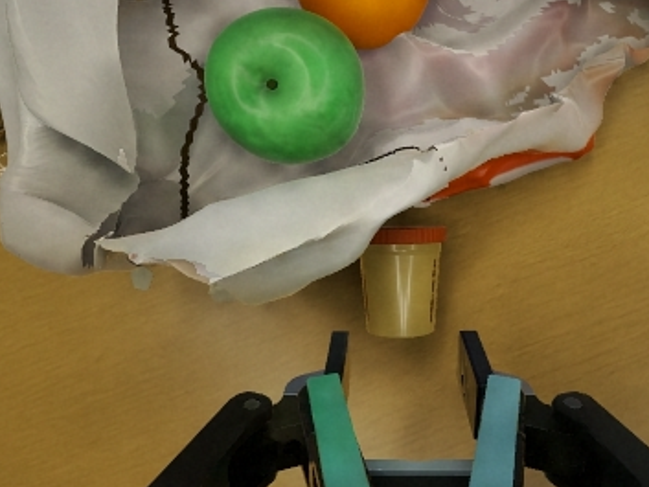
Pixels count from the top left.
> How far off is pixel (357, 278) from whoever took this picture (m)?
0.294 m
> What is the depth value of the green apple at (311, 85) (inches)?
9.0 in
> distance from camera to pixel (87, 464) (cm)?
30.5 cm
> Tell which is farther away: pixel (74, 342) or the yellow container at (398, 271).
pixel (74, 342)
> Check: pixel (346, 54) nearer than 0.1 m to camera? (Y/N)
N
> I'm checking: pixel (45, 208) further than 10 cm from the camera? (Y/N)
Y
